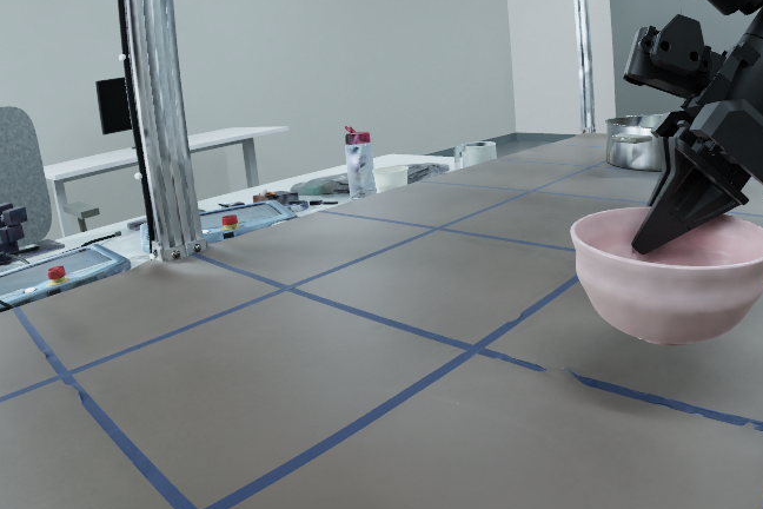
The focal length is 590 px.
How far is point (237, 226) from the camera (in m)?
1.066
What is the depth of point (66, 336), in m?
0.502
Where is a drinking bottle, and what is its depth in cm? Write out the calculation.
Position in the image: (363, 162)
Edge pixels: (357, 132), (362, 189)
Size in pixels = sqrt((362 - 357)^2 + (189 - 132)^2) = 57 px
Real size ≈ 13.0 cm
Depth = focal length * real size / size in pixels = 590 * 13.0 / 57 = 134.6 cm
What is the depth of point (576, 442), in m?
0.313
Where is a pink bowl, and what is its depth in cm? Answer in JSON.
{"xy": [714, 253], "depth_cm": 34.2}
